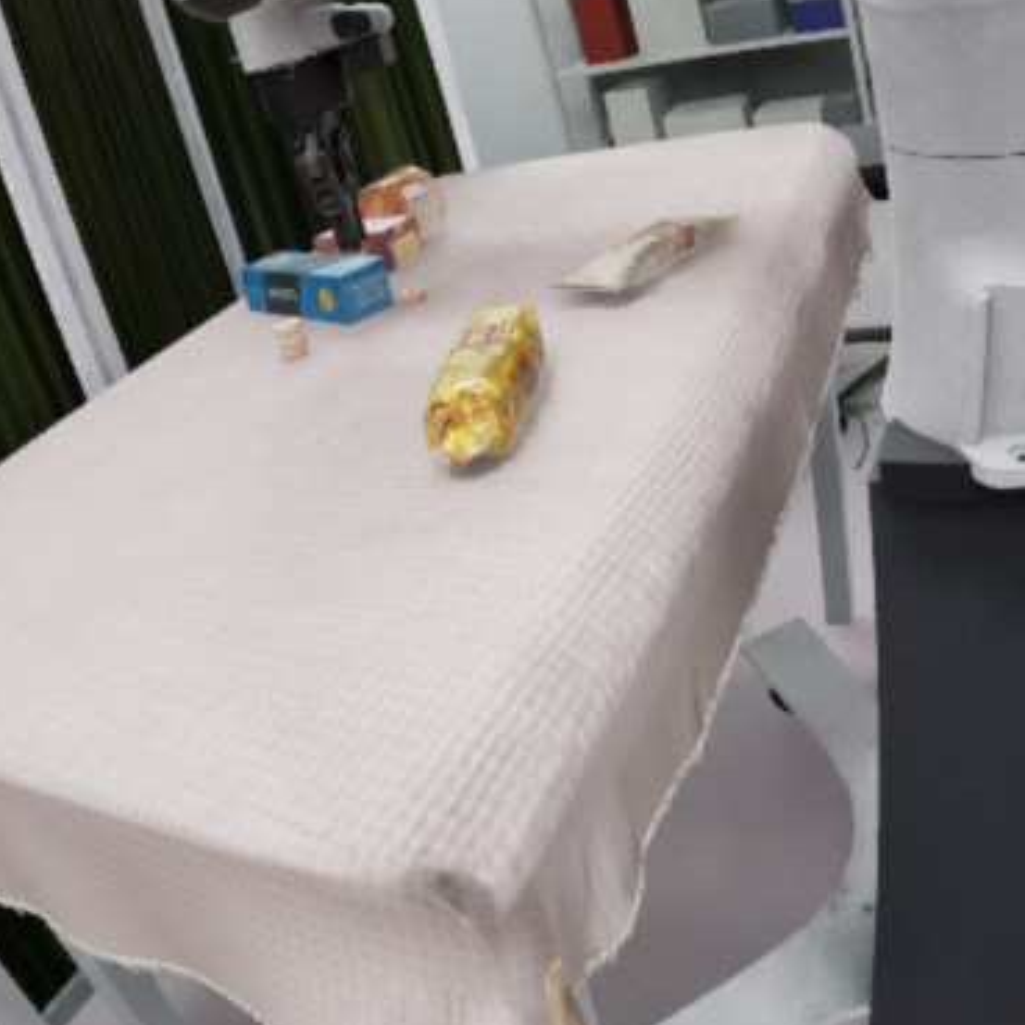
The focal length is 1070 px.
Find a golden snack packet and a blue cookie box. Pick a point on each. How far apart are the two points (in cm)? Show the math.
Golden snack packet: pixel (501, 348), depth ~ 65.9 cm
Blue cookie box: pixel (279, 287), depth ~ 103.5 cm
Difference across the image ~ 20.4 cm
Depth difference = 103.5 - 65.9 = 37.6 cm
Total distance = sqrt(difference across the image**2 + depth difference**2) = sqrt(20.4**2 + 37.6**2) = 42.8 cm
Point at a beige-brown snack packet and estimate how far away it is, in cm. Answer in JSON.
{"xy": [637, 256], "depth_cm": 82.4}
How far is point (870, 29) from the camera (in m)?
0.416
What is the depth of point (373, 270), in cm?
95.4
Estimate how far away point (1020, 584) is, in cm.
46.3
